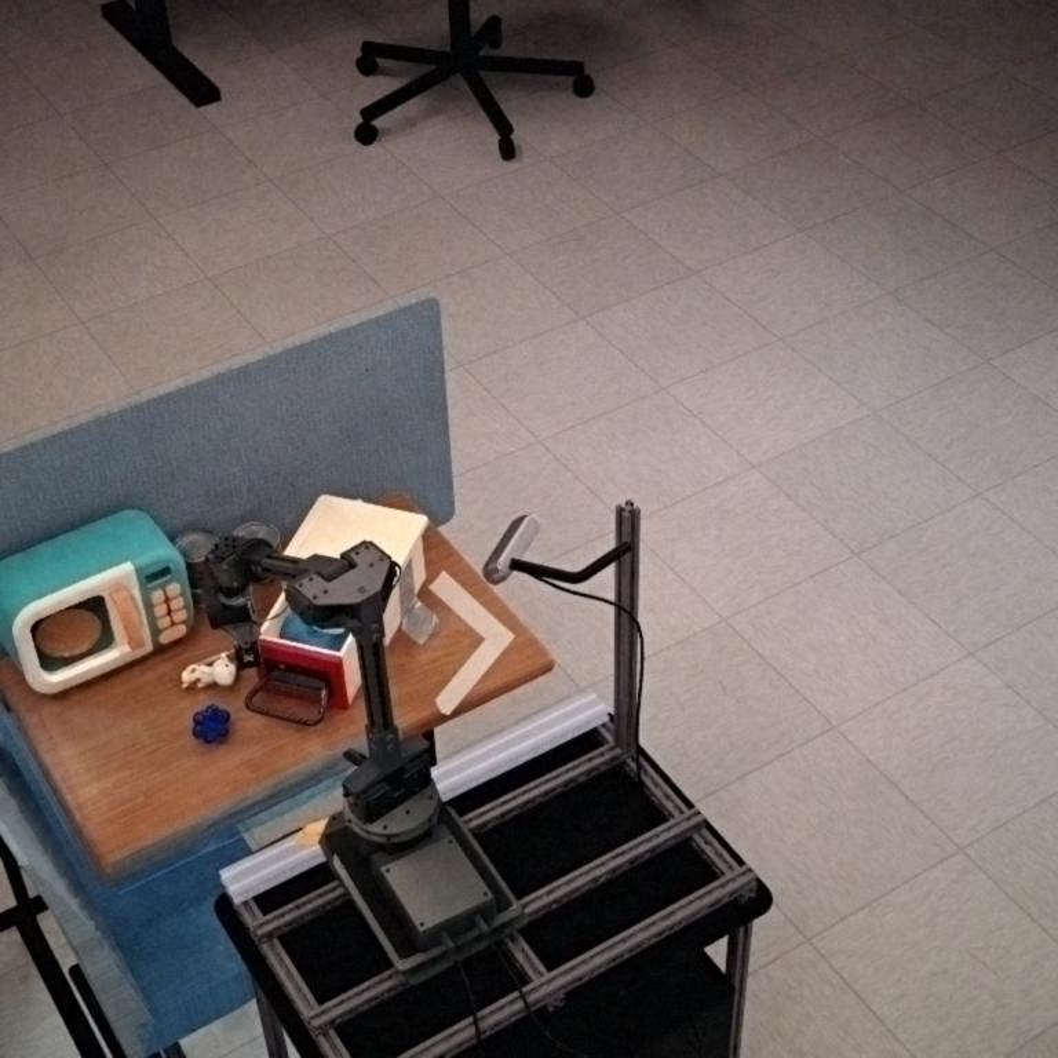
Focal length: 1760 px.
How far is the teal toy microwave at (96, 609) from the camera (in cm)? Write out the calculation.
True span: about 17.3 cm
Edges: (64, 534), (120, 665)
Apparent span = sqrt((120 - 64)^2 + (665 - 534)^2) = 142 px
Distance = focal length * true span / apparent span = 1760 * 17.3 / 142 = 214.4 cm
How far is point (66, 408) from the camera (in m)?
3.649
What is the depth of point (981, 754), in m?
2.893
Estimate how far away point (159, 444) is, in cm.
216.1
